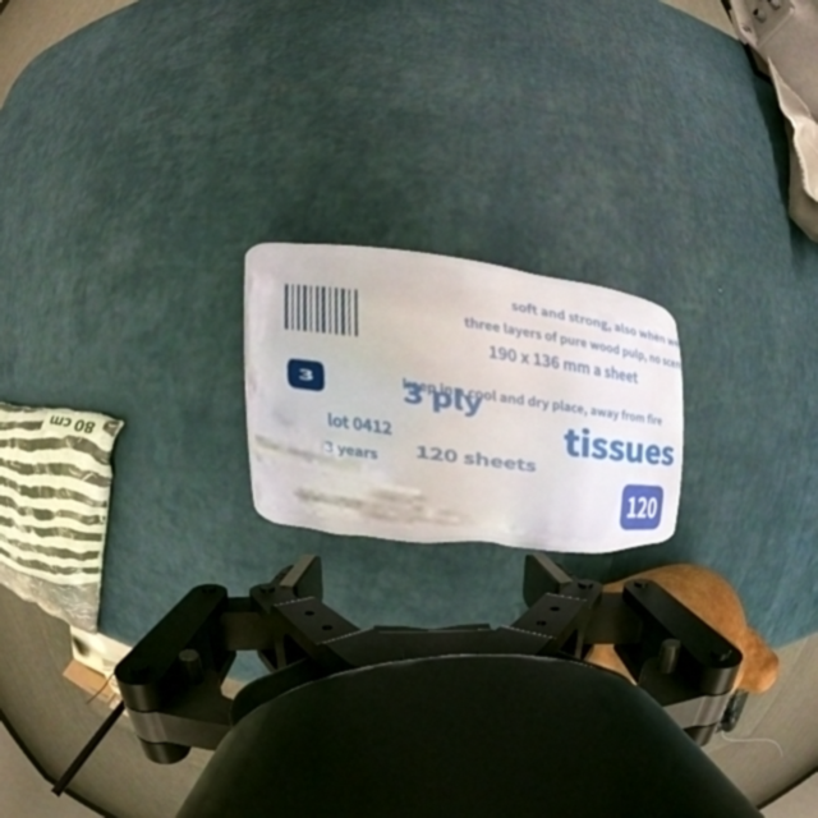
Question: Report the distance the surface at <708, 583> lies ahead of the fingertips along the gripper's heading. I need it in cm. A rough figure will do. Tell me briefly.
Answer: Something like 2 cm.

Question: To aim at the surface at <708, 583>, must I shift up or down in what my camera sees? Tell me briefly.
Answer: Down, in the camera frame.

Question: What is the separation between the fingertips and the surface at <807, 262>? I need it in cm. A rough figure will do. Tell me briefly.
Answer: The fingertips are 43 cm from the surface at <807, 262>.

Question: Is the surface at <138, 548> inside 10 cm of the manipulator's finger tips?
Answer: No.

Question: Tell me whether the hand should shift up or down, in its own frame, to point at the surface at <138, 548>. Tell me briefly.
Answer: It's down in the gripper's frame.

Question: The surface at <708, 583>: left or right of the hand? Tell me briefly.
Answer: The answer is right.

